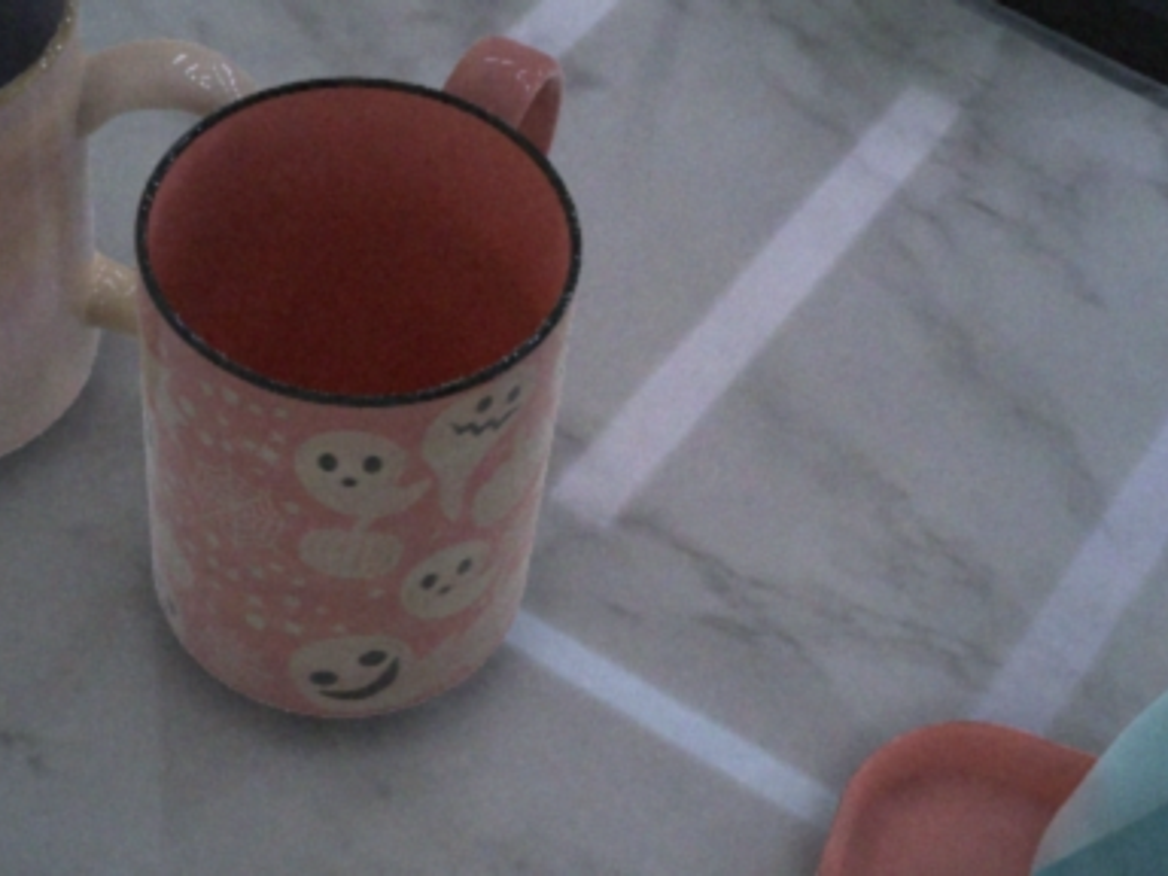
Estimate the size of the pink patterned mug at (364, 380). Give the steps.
Real size ≈ 13.9 cm
Opposite edges: (347, 76), (383, 714)
Size in pixels = √((383 − 347)² + (714 − 76)²) = 639 px
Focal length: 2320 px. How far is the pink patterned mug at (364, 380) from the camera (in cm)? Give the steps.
Depth = focal length × real size ÷ size in pixels = 2320 × 13.9 ÷ 639 = 50.5 cm
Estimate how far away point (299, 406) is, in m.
0.429
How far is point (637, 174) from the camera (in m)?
0.644
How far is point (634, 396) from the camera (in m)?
0.594
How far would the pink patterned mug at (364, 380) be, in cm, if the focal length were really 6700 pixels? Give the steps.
Depth = focal length × real size ÷ size in pixels = 6700 × 13.9 ÷ 639 = 145.7 cm
